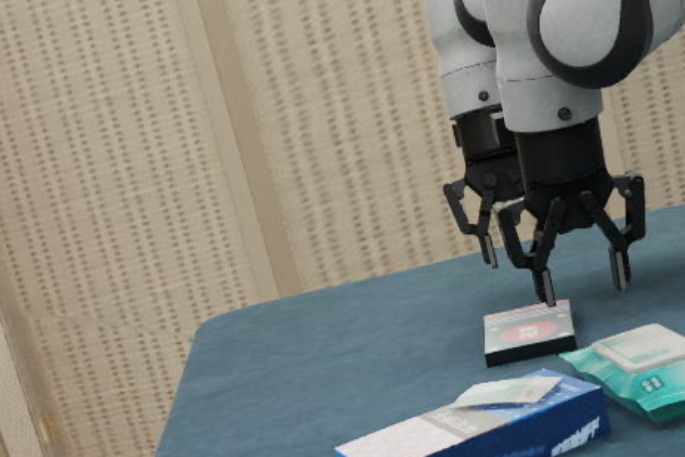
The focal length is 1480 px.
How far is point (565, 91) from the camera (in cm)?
126.3
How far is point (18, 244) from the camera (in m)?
2.331
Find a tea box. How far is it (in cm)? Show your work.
Position in the image: (506, 346)
Opposite edges: (485, 341), (573, 323)
Size in pixels = √((573 − 485)² + (341 − 323)²) = 90 px
True size ≈ 9.4 cm
Distance = focal length × true size / size in pixels = 1480 × 9.4 / 90 = 154.6 cm
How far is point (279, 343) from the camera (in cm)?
182.3
